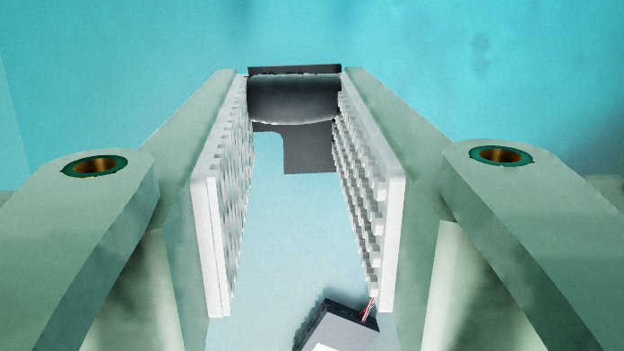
To center the flat grey component @ (332, 338) on the gripper's axis, what sideways and vertical motion is required? Give it in metres. Number only. Use signs: + is right and up. Answer: 0.016, -0.098
